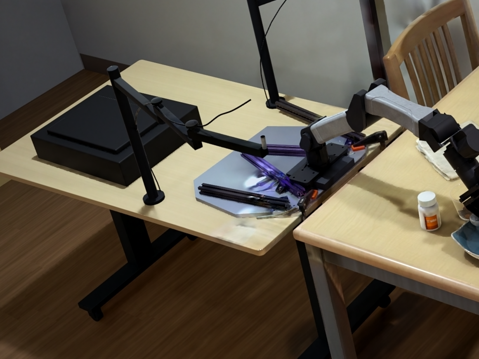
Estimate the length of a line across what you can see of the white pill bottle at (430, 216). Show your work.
Physical span ≈ 5.0 cm
Edge pixels: (419, 218), (439, 215)
Span in the image = √((439 − 419)² + (218 − 215)²) = 20 px
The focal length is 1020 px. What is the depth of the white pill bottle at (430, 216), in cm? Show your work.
Distance = focal length × physical span ÷ span in the image = 1020 × 5.0 ÷ 20 = 255.0 cm
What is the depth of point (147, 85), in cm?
368.4
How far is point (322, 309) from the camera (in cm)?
282.4
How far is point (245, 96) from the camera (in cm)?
345.0
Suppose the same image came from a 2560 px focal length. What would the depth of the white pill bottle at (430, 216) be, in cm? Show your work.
Distance = focal length × physical span ÷ span in the image = 2560 × 5.0 ÷ 20 = 640.0 cm
